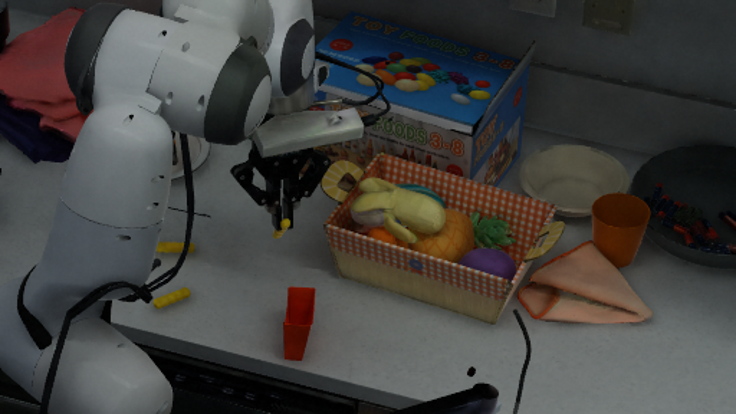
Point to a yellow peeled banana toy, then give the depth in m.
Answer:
[377,197], 2.917 m

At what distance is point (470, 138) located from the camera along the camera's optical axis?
2.995 m

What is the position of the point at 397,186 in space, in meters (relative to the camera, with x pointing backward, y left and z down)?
(-2.993, -0.040, -0.028)

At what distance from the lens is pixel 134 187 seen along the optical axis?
7.272 ft

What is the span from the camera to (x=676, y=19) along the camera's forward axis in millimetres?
3125

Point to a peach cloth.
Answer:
[588, 279]

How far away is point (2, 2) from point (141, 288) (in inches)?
43.93

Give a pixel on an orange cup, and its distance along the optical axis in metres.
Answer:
[621, 243], 2.996 metres

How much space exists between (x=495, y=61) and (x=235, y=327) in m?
0.549

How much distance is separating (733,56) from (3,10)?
3.531ft

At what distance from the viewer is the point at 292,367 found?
286.0 cm

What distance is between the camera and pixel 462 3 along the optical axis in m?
3.227

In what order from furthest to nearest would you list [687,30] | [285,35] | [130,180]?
[687,30], [285,35], [130,180]

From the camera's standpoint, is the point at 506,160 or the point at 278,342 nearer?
the point at 278,342

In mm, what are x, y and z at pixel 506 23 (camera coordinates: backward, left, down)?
(-3222, -201, -266)

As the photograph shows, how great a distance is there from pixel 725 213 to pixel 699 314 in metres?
0.213

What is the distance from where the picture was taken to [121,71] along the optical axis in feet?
7.393

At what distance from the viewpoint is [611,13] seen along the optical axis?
314.7 cm

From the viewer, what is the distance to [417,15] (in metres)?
3.265

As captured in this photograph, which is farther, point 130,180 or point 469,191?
point 469,191
